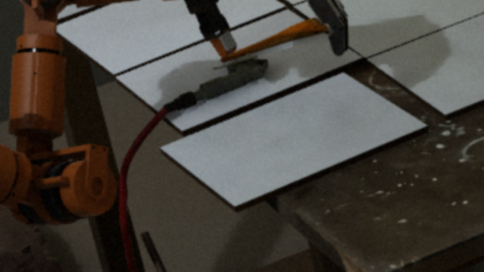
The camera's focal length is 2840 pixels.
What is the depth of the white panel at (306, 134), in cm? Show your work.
Real span ~ 30.1 cm
Endpoints: (195, 181), (389, 101)
Apparent span = sqrt((389 - 195)**2 + (181 - 101)**2) = 210 px
Distance from the camera = focal length * real span / apparent span = 2840 * 30.1 / 210 = 407.1 cm
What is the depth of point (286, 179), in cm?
378.1
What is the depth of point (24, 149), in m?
3.81
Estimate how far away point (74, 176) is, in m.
3.70
